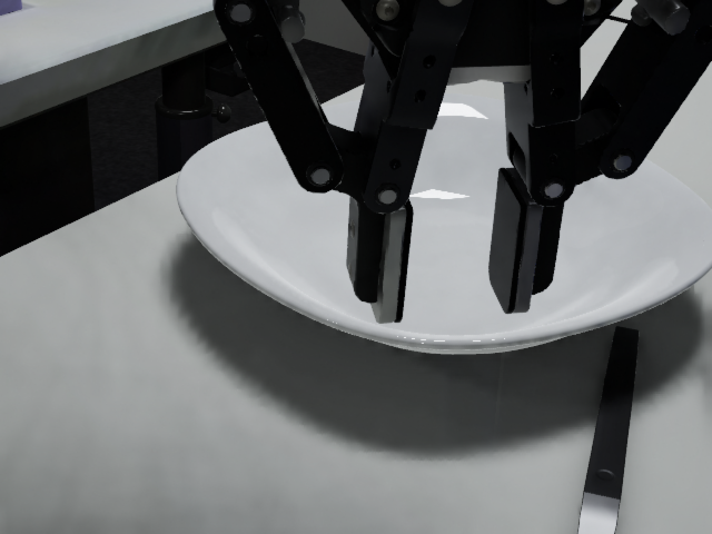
What margin of depth does the spot at (16, 423) have over the spot at (357, 184)? I need it in centimetres. No need to be exact. Answer in JSON. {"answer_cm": 11}
What margin of depth does the spot at (30, 203) have over the spot at (265, 273)? I need it in centimetres. No need to be exact. Answer in JSON. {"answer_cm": 39}
What margin of depth does the spot at (29, 233) have over the spot at (517, 88)? I need it in centimetres. No need to be exact. Answer in JSON. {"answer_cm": 54}
In this picture, how far from the camera is the spot at (207, 79)? I need it in centimetres. No need to be exact. Answer in JSON. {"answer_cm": 82}
